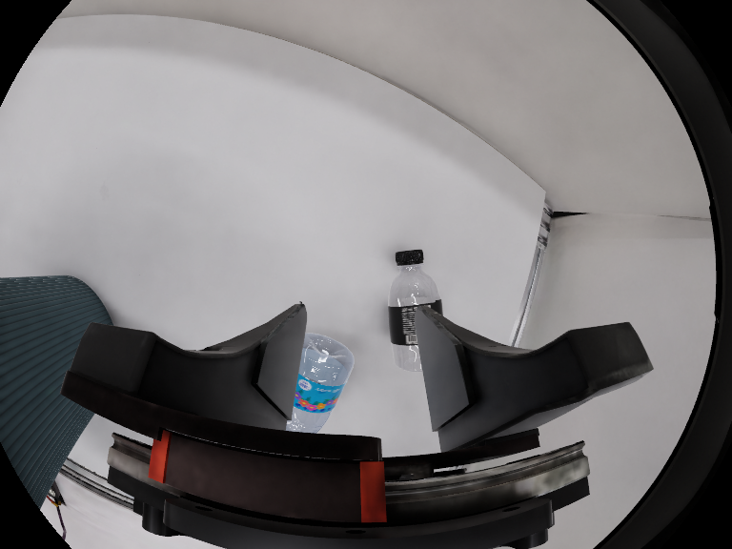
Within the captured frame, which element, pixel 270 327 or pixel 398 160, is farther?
pixel 398 160

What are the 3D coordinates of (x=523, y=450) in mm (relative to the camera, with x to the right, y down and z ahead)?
(49, 54, 64)

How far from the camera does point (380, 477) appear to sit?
0.98 inches

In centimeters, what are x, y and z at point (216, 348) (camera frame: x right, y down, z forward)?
(-4.7, 2.3, 7.7)

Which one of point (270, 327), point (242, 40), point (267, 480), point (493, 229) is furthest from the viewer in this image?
point (493, 229)

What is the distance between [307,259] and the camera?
299 millimetres

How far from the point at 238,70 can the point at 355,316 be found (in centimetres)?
33.6

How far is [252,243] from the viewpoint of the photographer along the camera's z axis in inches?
10.93

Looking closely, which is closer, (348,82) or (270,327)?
(270,327)

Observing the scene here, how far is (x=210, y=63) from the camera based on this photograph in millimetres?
231

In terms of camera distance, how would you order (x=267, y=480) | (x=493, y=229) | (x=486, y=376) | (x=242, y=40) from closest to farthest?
(x=267, y=480)
(x=486, y=376)
(x=242, y=40)
(x=493, y=229)

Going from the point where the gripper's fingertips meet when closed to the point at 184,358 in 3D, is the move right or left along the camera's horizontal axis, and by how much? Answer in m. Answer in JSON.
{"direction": "left", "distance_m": 0.033}

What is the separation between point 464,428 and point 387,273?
25.4 centimetres

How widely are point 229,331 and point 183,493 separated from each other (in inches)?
11.17

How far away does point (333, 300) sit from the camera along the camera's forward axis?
1.025ft

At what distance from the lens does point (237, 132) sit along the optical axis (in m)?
0.257

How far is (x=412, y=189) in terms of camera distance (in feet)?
1.083

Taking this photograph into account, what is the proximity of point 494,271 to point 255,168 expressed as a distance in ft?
1.150

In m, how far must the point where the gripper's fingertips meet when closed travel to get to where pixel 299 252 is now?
0.170

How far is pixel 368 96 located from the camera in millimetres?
300

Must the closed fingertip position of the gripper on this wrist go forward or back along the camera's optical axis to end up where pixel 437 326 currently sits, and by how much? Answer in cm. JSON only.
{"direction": "back", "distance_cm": 3.6}

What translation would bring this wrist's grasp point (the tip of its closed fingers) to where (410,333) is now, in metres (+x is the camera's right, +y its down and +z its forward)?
(0.049, 0.046, 0.136)

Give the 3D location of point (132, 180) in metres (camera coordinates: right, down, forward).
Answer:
(-0.263, -0.106, 0.222)

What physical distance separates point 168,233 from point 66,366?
0.175 metres

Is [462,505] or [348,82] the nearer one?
[462,505]

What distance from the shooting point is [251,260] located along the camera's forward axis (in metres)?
0.279

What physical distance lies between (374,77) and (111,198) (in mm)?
356
